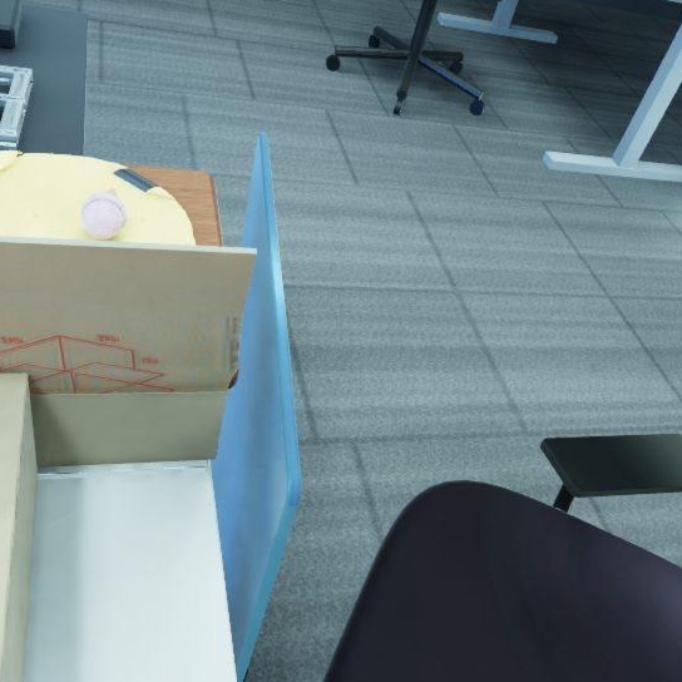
1. For the power supply brick at (4, 20) and the spot at (651, 532), which is farther from the camera? Use a full sentence.
Comparing the spot at (651, 532) and the power supply brick at (4, 20), the more distant object is the spot at (651, 532).
2. Determine whether the spot at (18, 334) or the spot at (103, 114) is closer to the camera. Use a full sentence.
In this photo, of the spot at (18, 334) and the spot at (103, 114), the one closer to the camera is the spot at (18, 334).
3. What's the depth to the spot at (87, 464)? Use a full sentence.
Along the camera's viewing axis, the spot at (87, 464) is 0.66 m out.
4. Distance between the power supply brick at (4, 20) and the spot at (87, 464) please
Use a full sentence.
The power supply brick at (4, 20) and the spot at (87, 464) sit about 0.77 m from each other.
